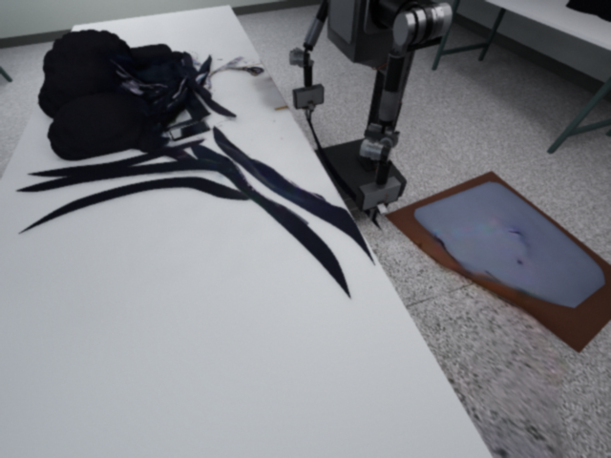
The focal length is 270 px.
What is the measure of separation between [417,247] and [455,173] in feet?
2.90

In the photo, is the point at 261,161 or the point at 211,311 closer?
the point at 211,311

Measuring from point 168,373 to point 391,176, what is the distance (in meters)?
1.56

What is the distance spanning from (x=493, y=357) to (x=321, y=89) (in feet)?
5.44

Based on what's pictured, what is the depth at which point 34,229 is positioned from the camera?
90.8cm

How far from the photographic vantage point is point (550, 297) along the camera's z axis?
5.159 feet

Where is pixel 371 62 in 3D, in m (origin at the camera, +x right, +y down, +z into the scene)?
(0.301, -0.755, 1.213)

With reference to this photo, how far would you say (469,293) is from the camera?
1631mm

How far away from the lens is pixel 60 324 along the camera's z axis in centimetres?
71.5

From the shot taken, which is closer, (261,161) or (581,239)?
(261,161)

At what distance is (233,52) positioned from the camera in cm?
172.7

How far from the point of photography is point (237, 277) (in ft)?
2.58

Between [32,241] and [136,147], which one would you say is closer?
[32,241]

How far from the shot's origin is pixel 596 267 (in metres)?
1.67

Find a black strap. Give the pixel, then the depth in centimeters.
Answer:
(326, 160), 128.5 centimeters

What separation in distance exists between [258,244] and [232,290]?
16.4cm

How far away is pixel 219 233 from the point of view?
0.88 metres

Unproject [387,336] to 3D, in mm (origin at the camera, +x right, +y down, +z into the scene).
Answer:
(207, 272, 679)
